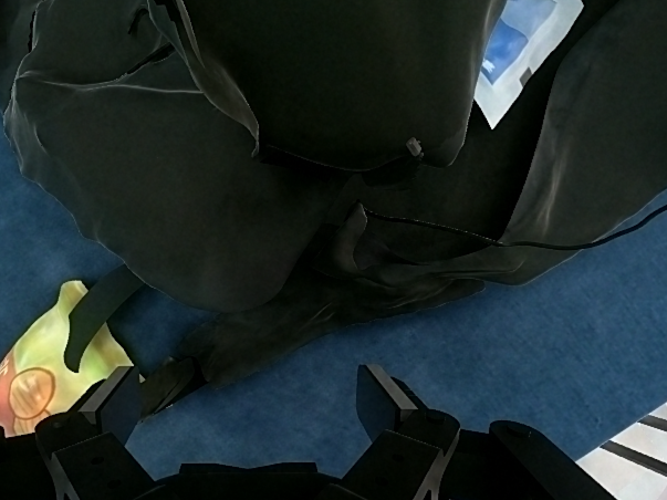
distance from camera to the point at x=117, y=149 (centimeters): 13
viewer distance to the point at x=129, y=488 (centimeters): 6
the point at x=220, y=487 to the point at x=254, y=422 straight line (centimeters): 15
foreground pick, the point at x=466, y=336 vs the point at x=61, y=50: point at x=61, y=50
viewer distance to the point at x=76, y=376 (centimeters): 17
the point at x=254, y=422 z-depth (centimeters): 21
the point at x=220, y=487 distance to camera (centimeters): 7
